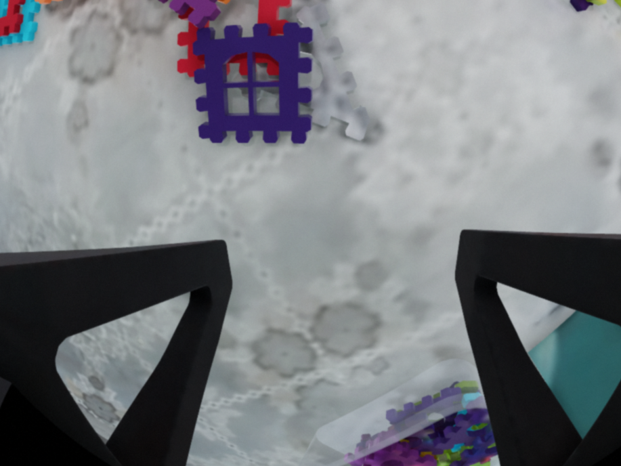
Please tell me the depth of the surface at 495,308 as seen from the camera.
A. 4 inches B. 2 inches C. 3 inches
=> C
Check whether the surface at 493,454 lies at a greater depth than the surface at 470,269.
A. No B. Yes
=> B
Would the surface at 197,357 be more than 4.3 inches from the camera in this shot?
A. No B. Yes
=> A
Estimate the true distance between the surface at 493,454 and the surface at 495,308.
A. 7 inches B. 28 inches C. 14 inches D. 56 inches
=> A
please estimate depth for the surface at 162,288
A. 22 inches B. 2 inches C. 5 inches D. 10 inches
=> B
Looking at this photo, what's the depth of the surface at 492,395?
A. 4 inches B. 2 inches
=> B
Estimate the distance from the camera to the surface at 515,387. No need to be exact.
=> 2 inches.
